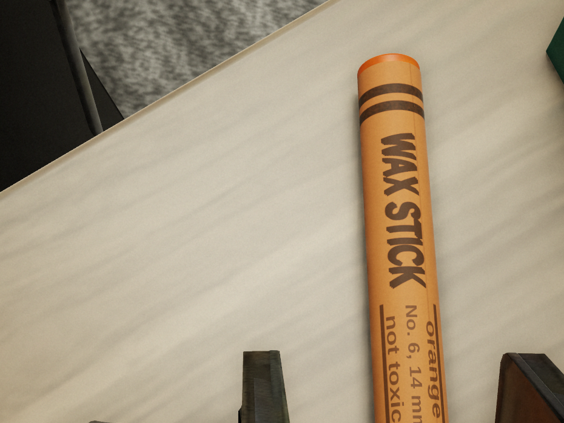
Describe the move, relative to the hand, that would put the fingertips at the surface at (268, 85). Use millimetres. 22 to the left, 51 up and 65 forward
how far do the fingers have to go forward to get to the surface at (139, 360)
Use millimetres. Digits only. 21
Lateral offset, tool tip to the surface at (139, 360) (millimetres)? 50 to the left
